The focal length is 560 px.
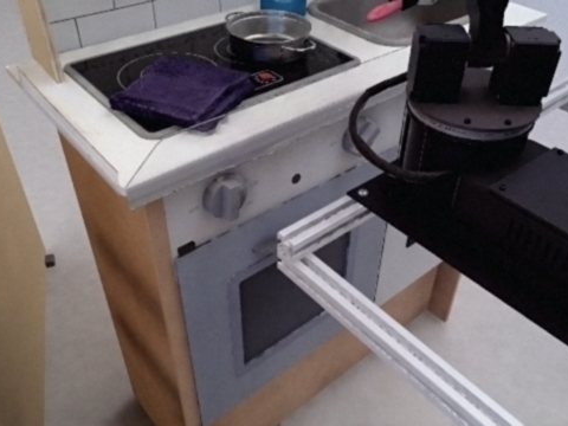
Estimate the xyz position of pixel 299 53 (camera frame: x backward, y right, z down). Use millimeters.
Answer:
(-639, 18, -181)

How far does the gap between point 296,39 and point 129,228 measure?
0.921 feet

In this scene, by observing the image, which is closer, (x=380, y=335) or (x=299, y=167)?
(x=380, y=335)

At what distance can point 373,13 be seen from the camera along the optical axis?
740 millimetres

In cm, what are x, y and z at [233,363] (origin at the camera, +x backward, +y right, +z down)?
(-72.1, -6.4, 19.3)

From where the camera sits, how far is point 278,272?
2.260 ft

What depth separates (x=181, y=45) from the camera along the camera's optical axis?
67.3 centimetres

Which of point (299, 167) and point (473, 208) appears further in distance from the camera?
point (299, 167)

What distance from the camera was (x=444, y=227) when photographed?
422 millimetres

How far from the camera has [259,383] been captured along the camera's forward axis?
796mm

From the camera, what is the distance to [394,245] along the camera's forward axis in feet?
2.828

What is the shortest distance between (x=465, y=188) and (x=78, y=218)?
1.276m

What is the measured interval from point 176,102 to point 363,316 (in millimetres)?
280

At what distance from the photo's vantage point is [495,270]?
0.400m

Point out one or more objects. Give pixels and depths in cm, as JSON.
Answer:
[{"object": "silver metal pot", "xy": [286, 45], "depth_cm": 61.6}, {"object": "oven knob", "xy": [220, 199], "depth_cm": 53.9}, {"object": "purple fabric", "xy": [204, 83], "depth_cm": 57.1}]

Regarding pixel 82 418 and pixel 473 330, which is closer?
pixel 82 418

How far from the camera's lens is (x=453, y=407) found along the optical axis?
14.11 inches

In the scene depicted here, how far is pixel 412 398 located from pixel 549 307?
2.510ft
